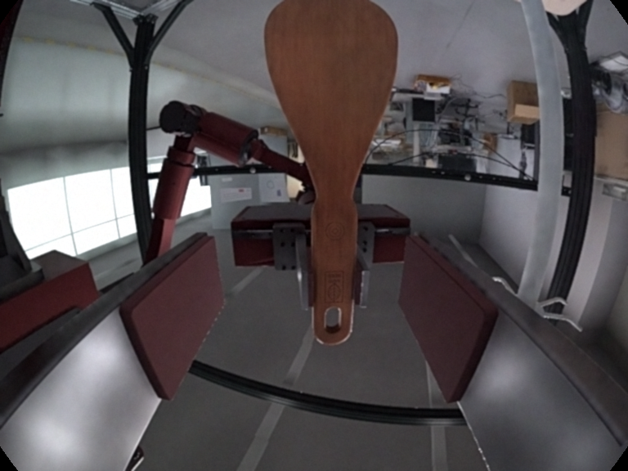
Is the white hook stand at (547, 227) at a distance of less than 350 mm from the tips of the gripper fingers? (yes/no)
Yes
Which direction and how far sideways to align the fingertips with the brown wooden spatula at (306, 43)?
Left 4 mm
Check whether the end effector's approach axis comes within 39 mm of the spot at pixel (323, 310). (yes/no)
No
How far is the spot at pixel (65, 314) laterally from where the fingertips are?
Left 337 mm
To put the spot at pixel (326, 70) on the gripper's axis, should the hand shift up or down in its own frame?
Up
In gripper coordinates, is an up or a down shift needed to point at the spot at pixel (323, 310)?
Down
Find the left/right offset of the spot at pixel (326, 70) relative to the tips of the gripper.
Right 7 mm
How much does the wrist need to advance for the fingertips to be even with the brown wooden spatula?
72 mm
